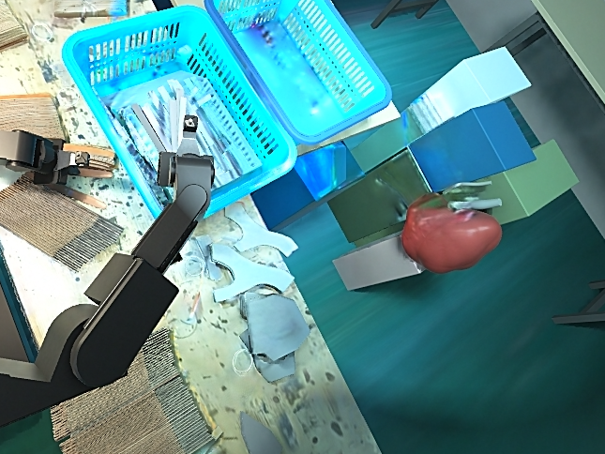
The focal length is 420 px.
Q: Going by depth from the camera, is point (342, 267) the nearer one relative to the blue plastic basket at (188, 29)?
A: No.
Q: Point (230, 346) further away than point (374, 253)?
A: No.
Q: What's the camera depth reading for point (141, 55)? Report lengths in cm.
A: 102.4
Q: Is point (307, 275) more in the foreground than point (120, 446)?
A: No.
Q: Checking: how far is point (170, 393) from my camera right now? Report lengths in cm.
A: 90.3
